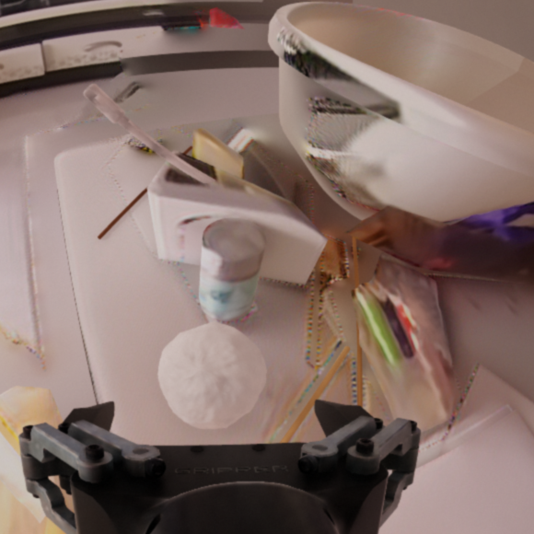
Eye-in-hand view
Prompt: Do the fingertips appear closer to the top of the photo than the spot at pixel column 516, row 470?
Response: Yes.

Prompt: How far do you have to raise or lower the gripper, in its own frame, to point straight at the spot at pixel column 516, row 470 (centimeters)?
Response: The up/down offset of the spot at pixel column 516, row 470 from the tool axis, in the gripper's frame, is 7.2 centimeters down.

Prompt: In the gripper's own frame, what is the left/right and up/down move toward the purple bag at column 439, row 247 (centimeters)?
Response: The sideways and vertical offset from the gripper's axis to the purple bag at column 439, row 247 is 21.4 centimeters right and 9.4 centimeters up.

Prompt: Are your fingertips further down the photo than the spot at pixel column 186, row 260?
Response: Yes.

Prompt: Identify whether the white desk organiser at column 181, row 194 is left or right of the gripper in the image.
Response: The white desk organiser at column 181, row 194? left.

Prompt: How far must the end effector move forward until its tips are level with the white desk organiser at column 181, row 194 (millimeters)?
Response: The white desk organiser at column 181, row 194 is 120 millimeters ahead.

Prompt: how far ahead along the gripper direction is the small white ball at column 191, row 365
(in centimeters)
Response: 2.3 centimeters.

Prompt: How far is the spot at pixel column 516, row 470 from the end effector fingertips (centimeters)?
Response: The fingertips are 24.2 centimeters from the spot at pixel column 516, row 470.

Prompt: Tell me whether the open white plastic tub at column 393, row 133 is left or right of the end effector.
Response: Right!

